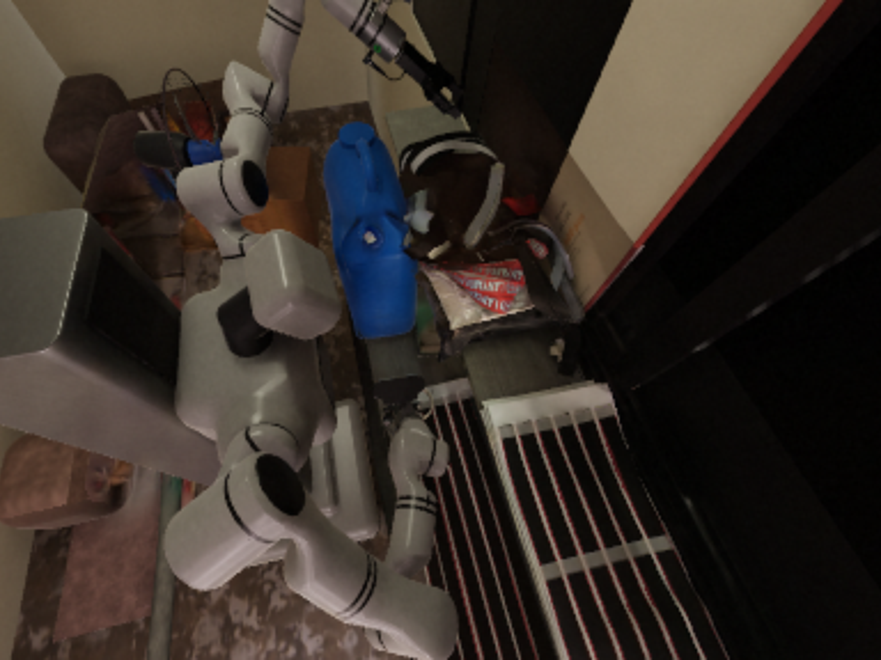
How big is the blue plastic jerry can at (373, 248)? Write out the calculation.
Real span ≈ 50.9 cm
Endpoints: (349, 124), (390, 336)
Span in pixels = √((390 − 349)² + (336 − 124)²) = 216 px
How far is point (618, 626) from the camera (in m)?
0.518
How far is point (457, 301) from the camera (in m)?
0.666
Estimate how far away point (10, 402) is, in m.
0.380
